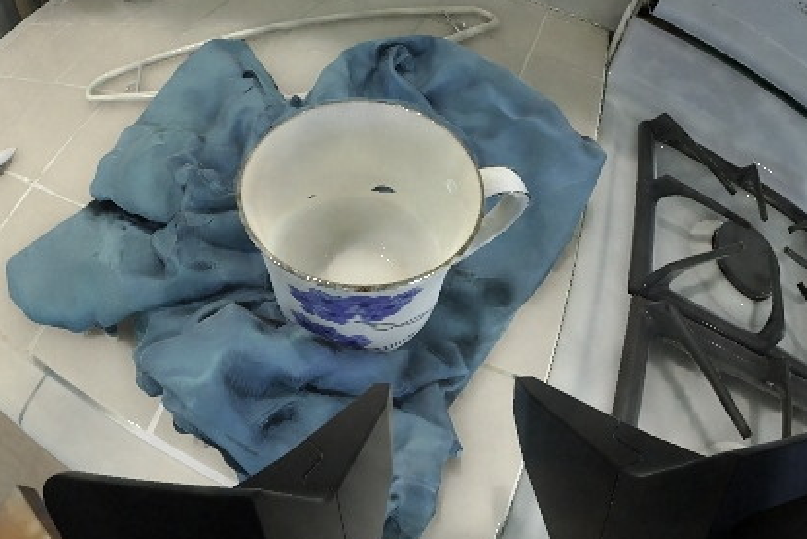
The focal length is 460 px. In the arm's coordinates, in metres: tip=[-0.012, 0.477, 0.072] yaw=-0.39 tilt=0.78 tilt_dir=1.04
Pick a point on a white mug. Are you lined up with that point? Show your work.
White mug: at (401, 250)
Going straight down, the gripper lands at: (414, 451)
Gap right in the image ≈ -0.002 m
Gap up in the image ≈ 0.112 m
Image right, in the arm's axes = (cos(yaw), sin(yaw)) = (cos(-0.39), sin(-0.39)) = (0.925, -0.380)
Image up, in the arm's axes = (-sin(yaw), cos(yaw)) = (0.380, 0.925)
Move = gap right * image right + gap up * image up = -0.002 * (0.925, -0.380) + 0.112 * (0.380, 0.925) = (0.041, 0.104) m
New position = tip + move = (-0.012, 0.477) + (0.041, 0.104) = (0.029, 0.581) m
Length of the move = sqrt(0.041^2 + 0.104^2) = 0.112 m
Lined up (within 0.02 m)? 0.112 >= 0.02, so no
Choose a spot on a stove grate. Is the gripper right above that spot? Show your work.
Stove grate: at (650, 322)
Going straight down, the gripper lands at: (414, 451)
Gap right in the image ≈ 0.164 m
Gap up in the image ≈ 0.079 m
Image right, in the arm's axes = (cos(yaw), sin(yaw)) = (cos(-0.39), sin(-0.39)) = (0.925, -0.380)
Image up, in the arm's axes = (-sin(yaw), cos(yaw)) = (0.380, 0.925)
Move = gap right * image right + gap up * image up = 0.164 * (0.925, -0.380) + 0.079 * (0.380, 0.925) = (0.182, 0.011) m
New position = tip + move = (-0.012, 0.477) + (0.182, 0.011) = (0.170, 0.488) m
Length of the move = sqrt(0.182^2 + 0.011^2) = 0.182 m
Lined up (within 0.02 m)? 0.182 >= 0.02, so no
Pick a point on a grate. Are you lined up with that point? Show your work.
Grate: at (652, 290)
Going straight down, the gripper lands at: (414, 451)
Gap right in the image ≈ 0.172 m
Gap up in the image ≈ 0.102 m
Image right, in the arm's axes = (cos(yaw), sin(yaw)) = (cos(-0.39), sin(-0.39)) = (0.925, -0.380)
Image up, in the arm's axes = (-sin(yaw), cos(yaw)) = (0.380, 0.925)
Move = gap right * image right + gap up * image up = 0.172 * (0.925, -0.380) + 0.102 * (0.380, 0.925) = (0.198, 0.029) m
New position = tip + move = (-0.012, 0.477) + (0.198, 0.029) = (0.186, 0.506) m
Length of the move = sqrt(0.198^2 + 0.029^2) = 0.200 m
Lined up (within 0.02 m)? 0.200 >= 0.02, so no
